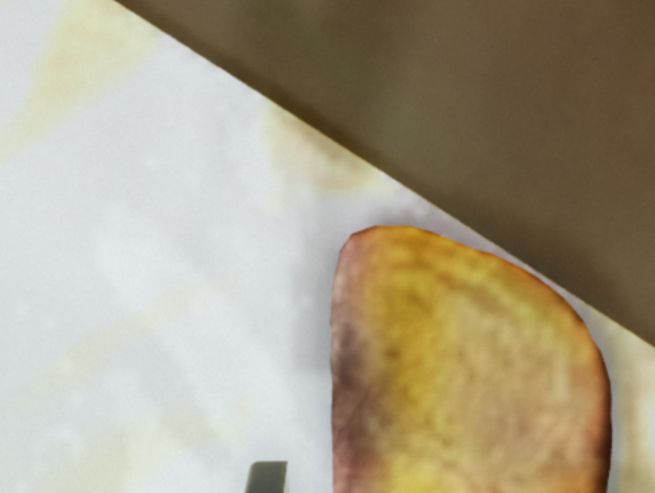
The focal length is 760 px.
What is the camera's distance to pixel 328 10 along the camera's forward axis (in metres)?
0.16

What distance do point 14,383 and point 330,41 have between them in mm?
97

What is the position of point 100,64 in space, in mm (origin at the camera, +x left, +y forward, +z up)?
(44, 156, 35)

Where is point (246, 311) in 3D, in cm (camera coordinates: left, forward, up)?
(1.7, 16.3, -1.4)

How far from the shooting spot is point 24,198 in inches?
6.26

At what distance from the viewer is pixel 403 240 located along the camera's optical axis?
0.16 meters

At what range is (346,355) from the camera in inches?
6.24

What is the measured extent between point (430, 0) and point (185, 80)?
0.05m

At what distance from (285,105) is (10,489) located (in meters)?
0.10

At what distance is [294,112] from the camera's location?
16.0 cm

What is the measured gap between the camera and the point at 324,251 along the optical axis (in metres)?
0.16

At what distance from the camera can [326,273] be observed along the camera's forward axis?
16.2 centimetres

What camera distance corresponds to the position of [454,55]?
0.520ft

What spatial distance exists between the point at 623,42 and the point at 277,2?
70mm

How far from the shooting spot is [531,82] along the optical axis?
0.523 feet

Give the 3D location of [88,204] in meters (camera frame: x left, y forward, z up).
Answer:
(0.049, 0.160, 0.008)

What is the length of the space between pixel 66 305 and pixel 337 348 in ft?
0.19
